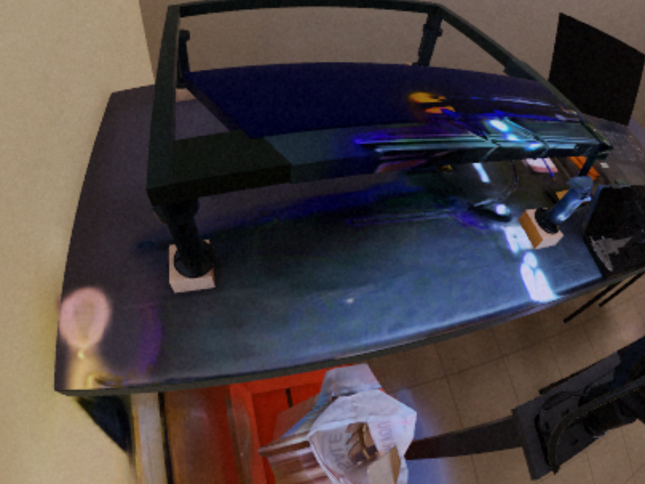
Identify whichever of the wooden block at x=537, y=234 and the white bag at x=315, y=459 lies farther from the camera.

The white bag.

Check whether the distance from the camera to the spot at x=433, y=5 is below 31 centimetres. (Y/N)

N.

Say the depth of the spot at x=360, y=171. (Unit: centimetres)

29.4 centimetres.

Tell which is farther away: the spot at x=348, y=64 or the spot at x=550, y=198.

The spot at x=550, y=198.

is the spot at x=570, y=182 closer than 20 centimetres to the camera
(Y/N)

N.

